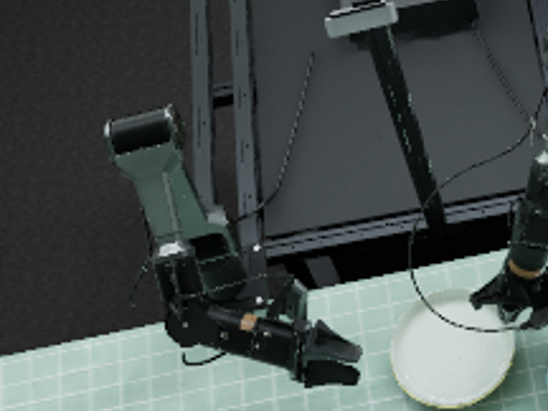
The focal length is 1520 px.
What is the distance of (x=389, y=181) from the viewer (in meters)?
2.456

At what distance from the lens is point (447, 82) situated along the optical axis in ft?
8.306

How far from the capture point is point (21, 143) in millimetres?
3654

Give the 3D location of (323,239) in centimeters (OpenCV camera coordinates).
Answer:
(8.0, 5.5, 244.3)

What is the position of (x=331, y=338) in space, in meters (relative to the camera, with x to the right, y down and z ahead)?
(0.075, 0.173, 1.991)

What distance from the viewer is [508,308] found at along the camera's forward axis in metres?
2.140

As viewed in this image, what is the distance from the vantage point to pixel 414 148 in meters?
2.193

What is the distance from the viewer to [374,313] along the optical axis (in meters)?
2.307

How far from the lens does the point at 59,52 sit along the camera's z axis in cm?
377.9

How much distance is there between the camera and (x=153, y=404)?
2.323 meters

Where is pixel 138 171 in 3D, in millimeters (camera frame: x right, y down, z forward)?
(-176, -45, 2018)

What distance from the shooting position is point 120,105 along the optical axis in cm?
364.1
